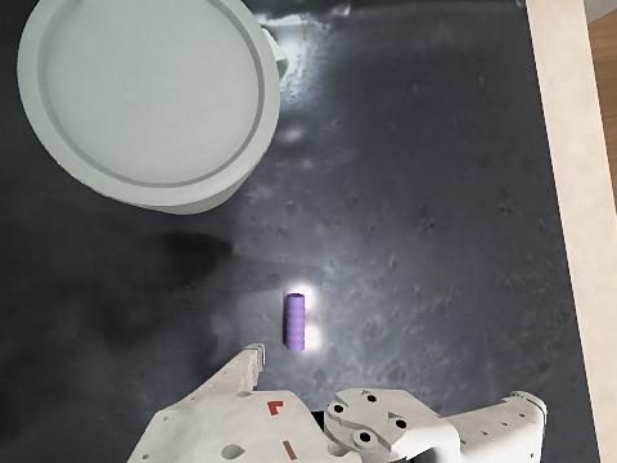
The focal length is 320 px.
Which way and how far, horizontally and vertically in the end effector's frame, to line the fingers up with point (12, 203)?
6.4 inches to the left and 2.8 inches up
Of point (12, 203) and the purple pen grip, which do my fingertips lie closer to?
the purple pen grip
